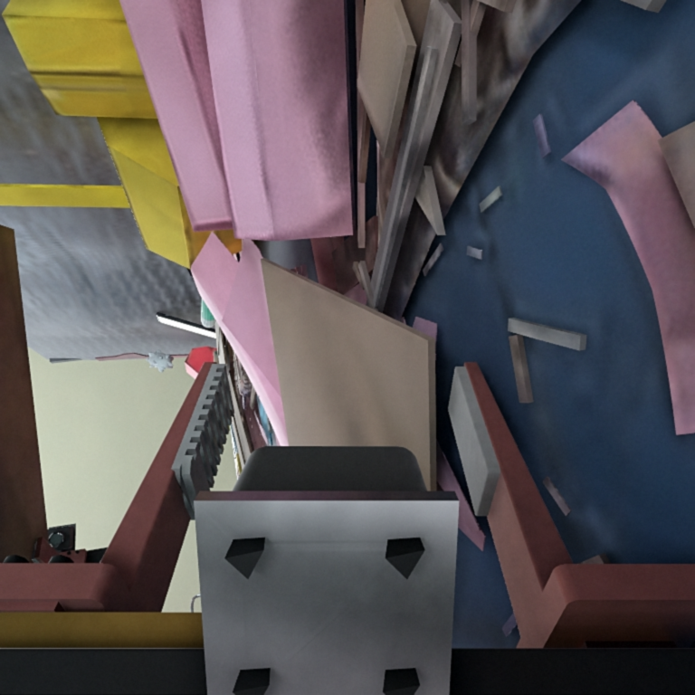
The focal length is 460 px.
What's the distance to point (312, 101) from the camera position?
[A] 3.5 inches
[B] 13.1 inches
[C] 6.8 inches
C
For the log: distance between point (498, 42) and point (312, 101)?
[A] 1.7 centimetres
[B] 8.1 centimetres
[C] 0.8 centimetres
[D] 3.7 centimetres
B
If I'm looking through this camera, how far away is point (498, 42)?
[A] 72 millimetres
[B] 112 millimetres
B
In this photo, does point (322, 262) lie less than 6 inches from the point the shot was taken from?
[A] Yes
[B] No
B
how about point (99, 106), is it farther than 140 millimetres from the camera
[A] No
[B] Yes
B
